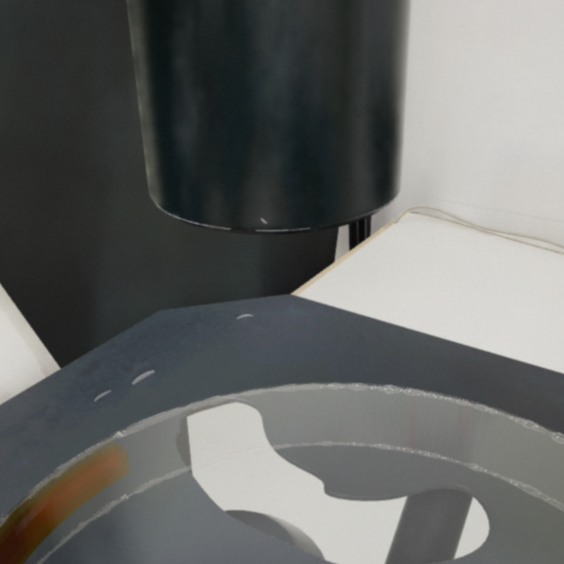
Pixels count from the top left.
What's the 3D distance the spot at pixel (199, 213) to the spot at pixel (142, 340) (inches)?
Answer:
approximately 4.9 in
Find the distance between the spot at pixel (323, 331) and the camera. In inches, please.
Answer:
approximately 9.2 in
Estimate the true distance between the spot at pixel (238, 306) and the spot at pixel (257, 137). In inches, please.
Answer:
approximately 5.8 in
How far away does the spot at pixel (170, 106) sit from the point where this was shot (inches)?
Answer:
approximately 4.3 in
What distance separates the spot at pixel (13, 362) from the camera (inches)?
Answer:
approximately 9.1 in
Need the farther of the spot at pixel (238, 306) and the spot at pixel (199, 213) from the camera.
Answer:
the spot at pixel (238, 306)
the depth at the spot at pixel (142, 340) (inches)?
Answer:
approximately 9.1 in
